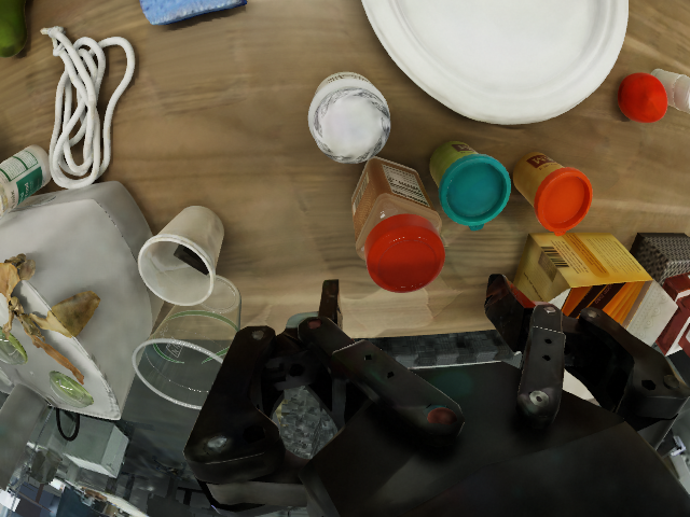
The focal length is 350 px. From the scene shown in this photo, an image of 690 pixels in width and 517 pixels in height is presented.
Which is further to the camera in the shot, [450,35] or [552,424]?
[450,35]

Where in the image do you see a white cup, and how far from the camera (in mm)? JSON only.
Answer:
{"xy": [198, 285], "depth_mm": 267}

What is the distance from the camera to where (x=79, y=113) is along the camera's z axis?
8.13 inches

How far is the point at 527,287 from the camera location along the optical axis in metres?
0.306

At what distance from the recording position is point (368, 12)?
18.1 centimetres

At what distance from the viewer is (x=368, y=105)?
0.161m

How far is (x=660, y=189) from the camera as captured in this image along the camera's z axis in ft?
0.890

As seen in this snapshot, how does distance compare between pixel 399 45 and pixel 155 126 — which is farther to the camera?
pixel 155 126

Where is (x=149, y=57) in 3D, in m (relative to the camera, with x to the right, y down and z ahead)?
(-0.146, -0.150, 0.204)

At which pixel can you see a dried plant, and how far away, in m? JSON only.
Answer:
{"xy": [74, 316], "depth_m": 0.168}

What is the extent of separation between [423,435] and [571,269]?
25.7 cm

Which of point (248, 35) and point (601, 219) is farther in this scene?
point (601, 219)

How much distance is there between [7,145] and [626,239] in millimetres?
670

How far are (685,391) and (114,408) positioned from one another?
12.67 inches

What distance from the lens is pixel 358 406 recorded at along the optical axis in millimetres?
100

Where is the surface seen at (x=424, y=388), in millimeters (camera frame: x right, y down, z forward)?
(19, 31, 79)

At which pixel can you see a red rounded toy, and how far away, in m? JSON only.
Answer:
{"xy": [643, 100], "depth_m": 0.188}

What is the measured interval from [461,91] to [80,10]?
30.1 centimetres

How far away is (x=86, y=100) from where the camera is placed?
0.654 ft

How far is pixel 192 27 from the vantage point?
0.196 meters
